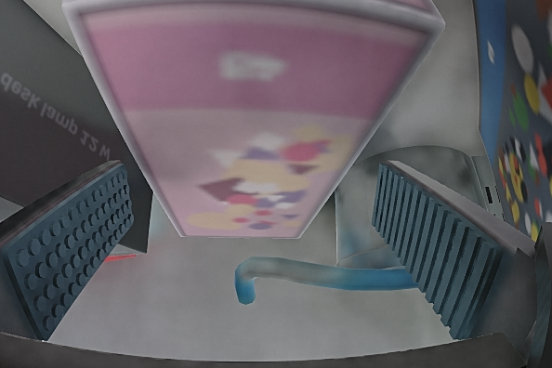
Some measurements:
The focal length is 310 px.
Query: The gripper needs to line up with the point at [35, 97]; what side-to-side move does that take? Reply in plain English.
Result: The off-center distance of the point at [35, 97] from the gripper centerline is 11.2 centimetres left.
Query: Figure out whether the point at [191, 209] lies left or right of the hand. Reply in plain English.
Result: From the hand's current position, the point at [191, 209] is to the left.
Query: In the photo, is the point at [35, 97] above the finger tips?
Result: Yes.
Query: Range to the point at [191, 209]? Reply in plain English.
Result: The point at [191, 209] lies at roughly 14.6 centimetres from the camera.
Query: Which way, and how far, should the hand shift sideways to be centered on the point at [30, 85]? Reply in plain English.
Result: The side offset from the fingertips to the point at [30, 85] works out to 11.4 centimetres left.
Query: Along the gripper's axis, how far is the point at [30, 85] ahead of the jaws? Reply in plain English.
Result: The gripper's remaining advance to be level with the point at [30, 85] is 2.9 centimetres.
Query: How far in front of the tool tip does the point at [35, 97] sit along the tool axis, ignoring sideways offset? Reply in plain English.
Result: The along-axis distance from the fingertips to the point at [35, 97] works out to 3.1 centimetres.
